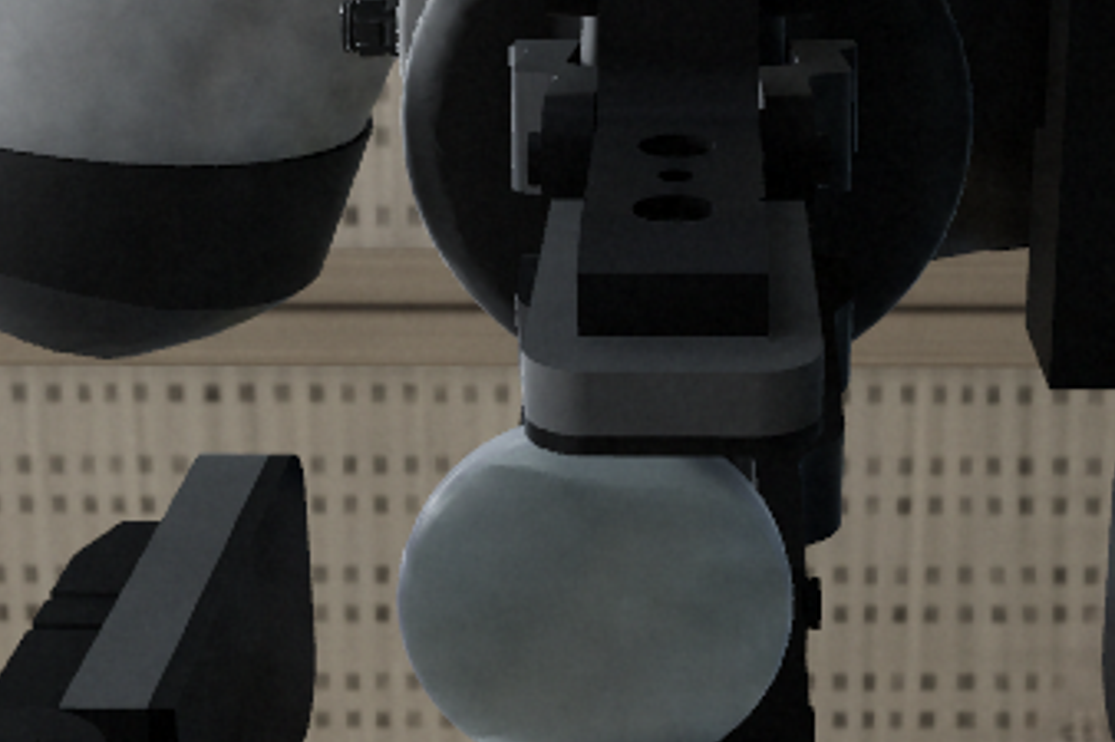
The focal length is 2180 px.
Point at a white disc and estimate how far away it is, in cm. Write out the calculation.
Pixel: (529, 664)
Endpoints: (399, 578), (787, 641)
Apparent size = √((787 - 399)² + (641 - 578)²) = 393 px
Physical size ≈ 2.9 cm
Depth = focal length · physical size / apparent size = 2180 · 2.9 / 393 = 16.1 cm
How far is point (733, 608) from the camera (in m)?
0.161
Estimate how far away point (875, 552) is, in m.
1.146
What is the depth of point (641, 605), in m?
0.160
